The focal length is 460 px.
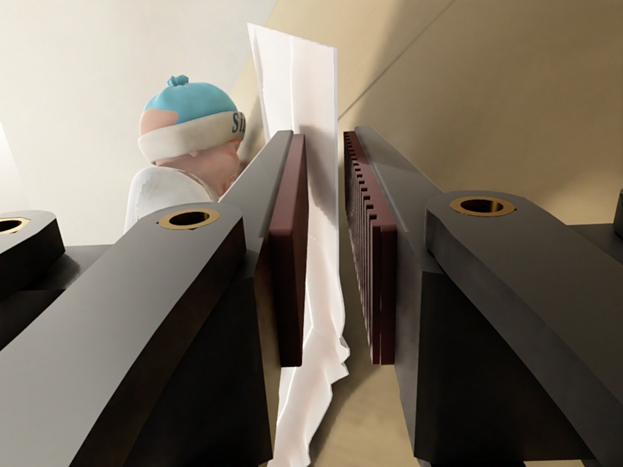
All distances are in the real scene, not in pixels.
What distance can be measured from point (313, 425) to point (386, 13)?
0.22 m

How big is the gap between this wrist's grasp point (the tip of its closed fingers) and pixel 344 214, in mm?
109

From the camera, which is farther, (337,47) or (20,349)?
(337,47)

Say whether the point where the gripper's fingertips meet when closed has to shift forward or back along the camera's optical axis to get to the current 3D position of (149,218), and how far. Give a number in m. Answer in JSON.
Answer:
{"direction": "back", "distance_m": 0.076}

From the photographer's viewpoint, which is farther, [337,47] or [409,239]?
[337,47]

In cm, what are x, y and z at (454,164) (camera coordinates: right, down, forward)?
(4.9, -2.4, 15.8)

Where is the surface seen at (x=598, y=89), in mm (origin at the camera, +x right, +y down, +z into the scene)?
(70, -35, 112)

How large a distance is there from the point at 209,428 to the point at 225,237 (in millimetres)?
23

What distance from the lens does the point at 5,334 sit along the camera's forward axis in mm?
46

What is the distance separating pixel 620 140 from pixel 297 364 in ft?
0.29

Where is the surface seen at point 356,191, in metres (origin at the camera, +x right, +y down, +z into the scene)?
(0.008, -0.007, 0.081)

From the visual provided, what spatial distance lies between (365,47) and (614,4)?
172 mm

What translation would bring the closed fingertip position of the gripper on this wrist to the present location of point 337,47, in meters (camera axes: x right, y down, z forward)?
(0.015, -0.116, 0.204)

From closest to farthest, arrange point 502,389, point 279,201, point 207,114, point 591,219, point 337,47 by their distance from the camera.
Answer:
point 502,389 < point 279,201 < point 591,219 < point 337,47 < point 207,114

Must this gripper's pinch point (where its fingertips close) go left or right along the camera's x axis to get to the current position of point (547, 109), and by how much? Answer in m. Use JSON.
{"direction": "right", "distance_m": 0.060}

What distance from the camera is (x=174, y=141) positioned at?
1.591 feet

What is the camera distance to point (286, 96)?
15.0cm

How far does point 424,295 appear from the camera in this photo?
44mm

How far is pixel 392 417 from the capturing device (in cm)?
14.9

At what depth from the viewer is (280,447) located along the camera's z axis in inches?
7.92

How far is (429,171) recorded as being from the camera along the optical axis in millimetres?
170

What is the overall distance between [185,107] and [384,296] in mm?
479

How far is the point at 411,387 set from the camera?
5.2 centimetres

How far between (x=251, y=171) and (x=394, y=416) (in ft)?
0.34

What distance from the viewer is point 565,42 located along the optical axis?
0.415 feet

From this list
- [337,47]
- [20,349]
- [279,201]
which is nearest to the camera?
[20,349]
